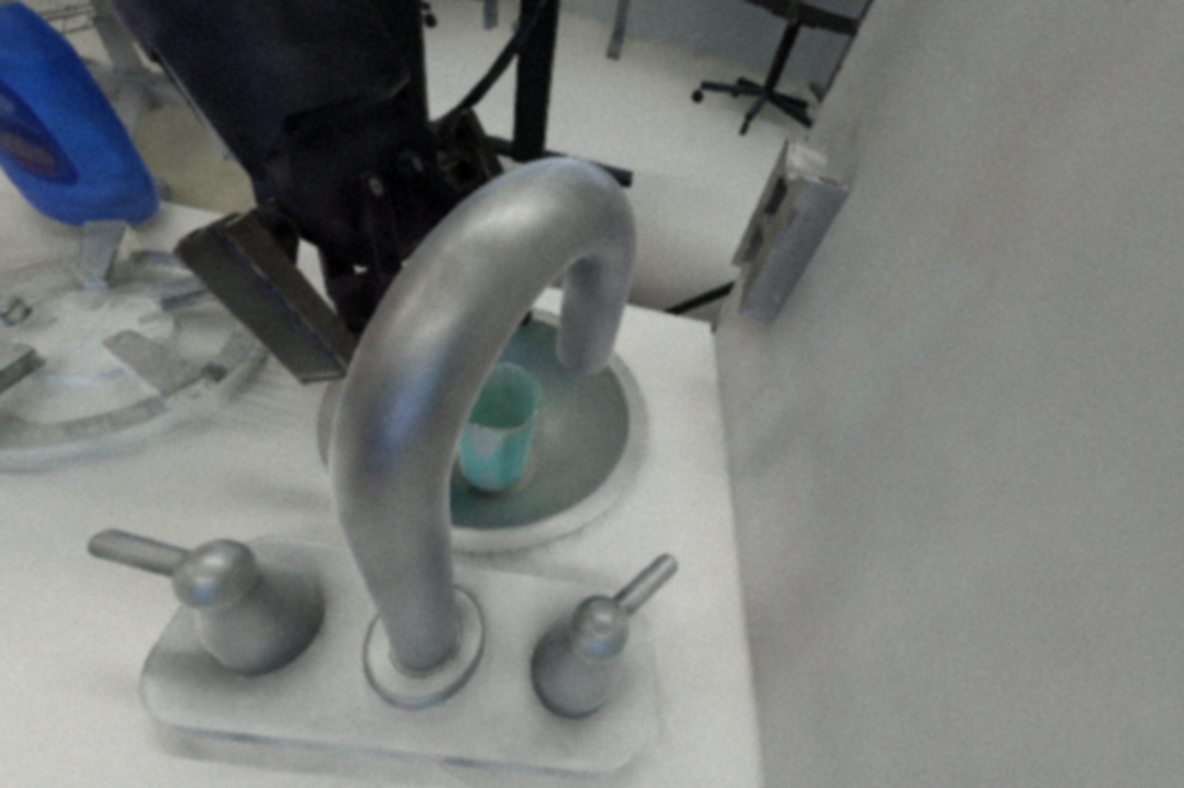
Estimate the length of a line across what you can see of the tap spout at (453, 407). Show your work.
True size ≈ 8.7 cm
Opposite edges: (361, 577), (587, 161)
Apparent size = √((587 - 361)² + (577 - 161)²) = 473 px
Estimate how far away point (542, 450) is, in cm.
30.9
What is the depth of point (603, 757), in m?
0.148
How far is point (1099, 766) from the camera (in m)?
0.076
